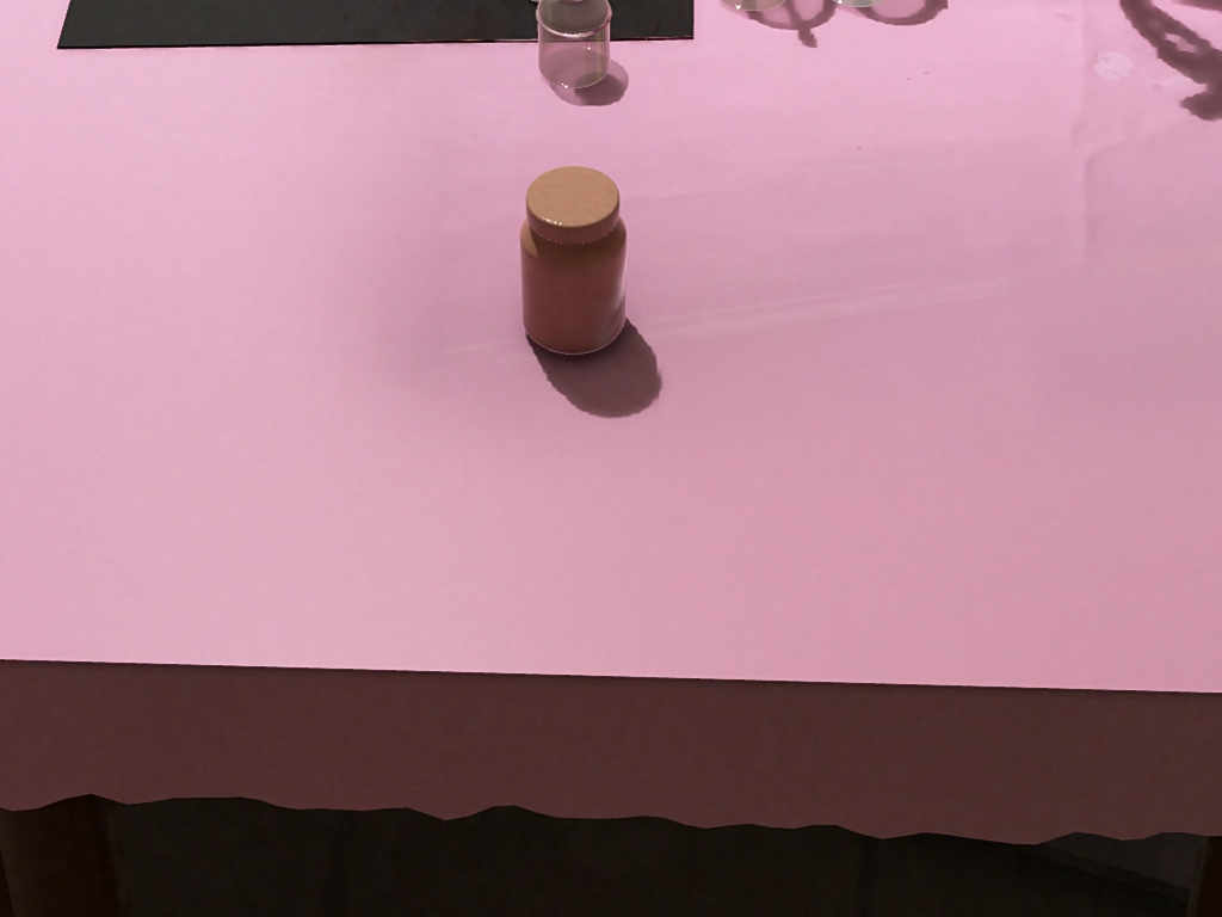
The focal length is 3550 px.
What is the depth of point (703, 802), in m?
1.94
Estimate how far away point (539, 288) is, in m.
1.99
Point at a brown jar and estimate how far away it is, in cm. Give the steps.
Location: (554, 301)
Edges: (572, 166), (572, 354)
Apparent size = 354 - 166 = 188 px
Actual size: about 10.9 cm
Depth = focal length * actual size / apparent size = 3550 * 10.9 / 188 = 205.8 cm
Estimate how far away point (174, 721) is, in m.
1.91
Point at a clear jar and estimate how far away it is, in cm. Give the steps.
Location: (563, 38)
Edges: (538, 44), (609, 44)
Apparent size = 609 - 538 = 71 px
Actual size: about 4.4 cm
Depth = focal length * actual size / apparent size = 3550 * 4.4 / 71 = 220.0 cm
